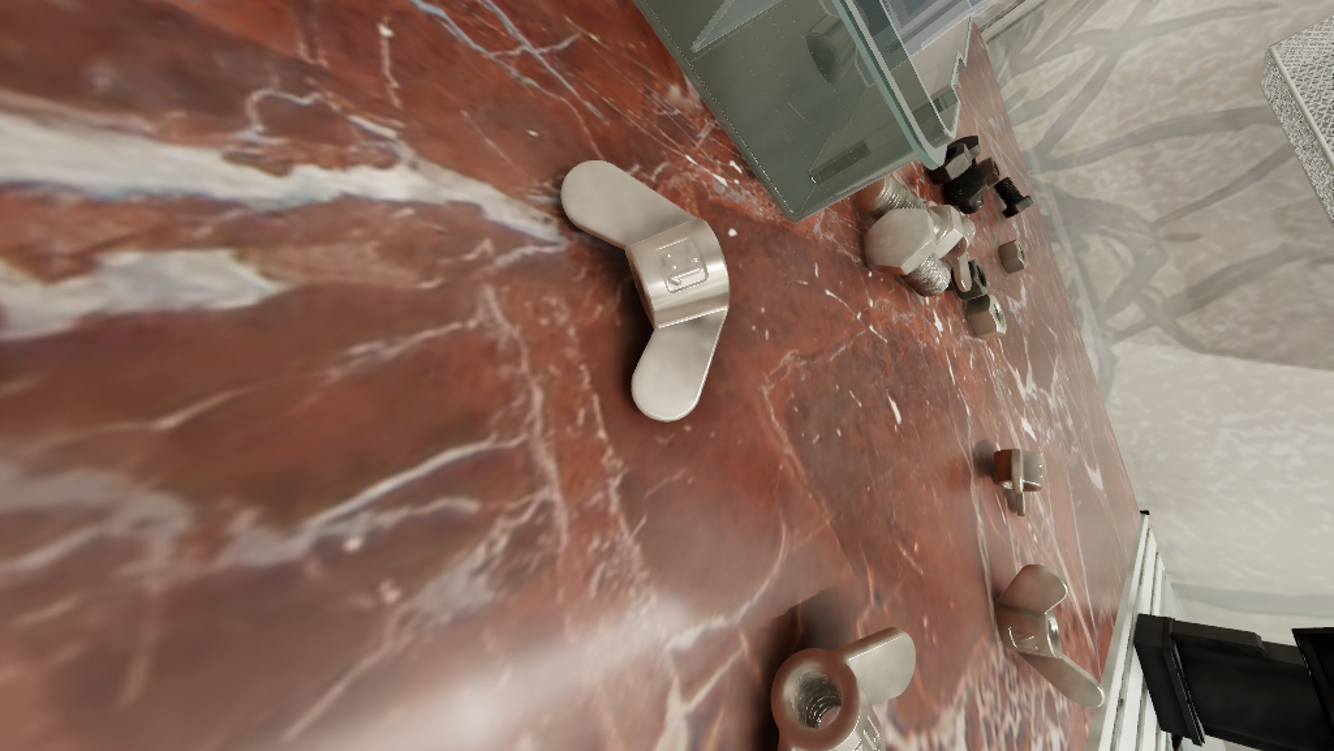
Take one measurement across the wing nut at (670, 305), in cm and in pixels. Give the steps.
Real size: about 4.8 cm
Endpoints: (620, 169), (702, 392)
Apparent size = sqrt((702 - 620)^2 + (392 - 169)^2) = 238 px
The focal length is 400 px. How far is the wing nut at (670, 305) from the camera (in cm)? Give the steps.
Depth = focal length * real size / apparent size = 400 * 4.8 / 238 = 8.1 cm
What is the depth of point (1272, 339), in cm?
45.1
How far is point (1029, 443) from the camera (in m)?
0.26
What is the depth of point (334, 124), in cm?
6.3
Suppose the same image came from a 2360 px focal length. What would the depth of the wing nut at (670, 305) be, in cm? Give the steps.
Depth = focal length * real size / apparent size = 2360 * 4.8 / 238 = 47.6 cm
